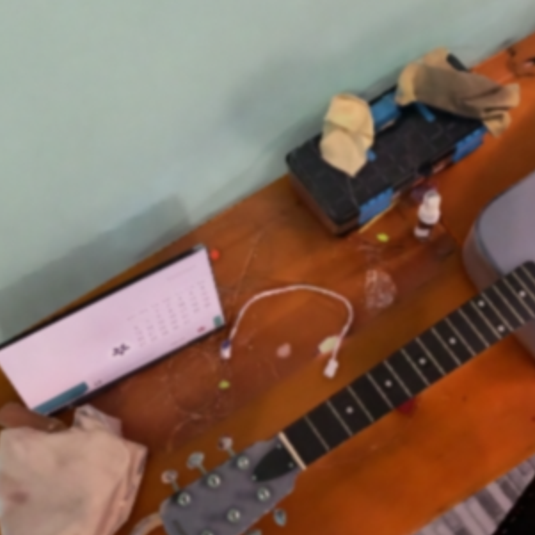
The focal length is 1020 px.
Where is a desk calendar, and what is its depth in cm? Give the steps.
Position in the image: (84, 335)
Opposite edges: (14, 386), (216, 285)
Size in pixels = √((216 − 14)² + (386 − 285)²) = 226 px
Real size ≈ 25.6 cm
Depth = focal length × real size / size in pixels = 1020 × 25.6 / 226 = 115.5 cm
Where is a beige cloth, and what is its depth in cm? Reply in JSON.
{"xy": [102, 471], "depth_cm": 114.6}
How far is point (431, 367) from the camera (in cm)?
114.1
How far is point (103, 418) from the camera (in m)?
1.217
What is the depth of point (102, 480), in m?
1.144
